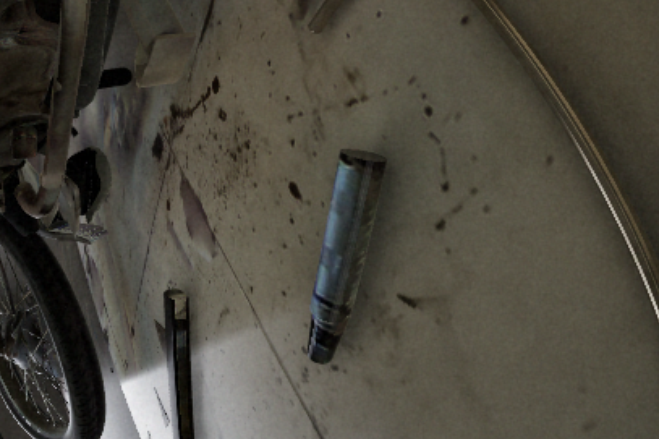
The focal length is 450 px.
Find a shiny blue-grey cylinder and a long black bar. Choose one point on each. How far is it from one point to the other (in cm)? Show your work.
Shiny blue-grey cylinder: at (329, 319), depth ≈ 26.9 cm
Long black bar: at (187, 428), depth ≈ 56.0 cm
Gap across the image ≈ 25.4 cm
Depth gap = 56.0 − 26.9 = 29.1 cm
Distance = √(gap across the image² + depth gap²) = √(25.4² + 29.1²) = 38.6 cm
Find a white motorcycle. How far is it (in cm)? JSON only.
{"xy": [52, 18], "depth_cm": 35.7}
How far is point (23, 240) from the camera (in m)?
0.710
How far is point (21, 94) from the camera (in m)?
0.385
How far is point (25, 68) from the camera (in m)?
0.369
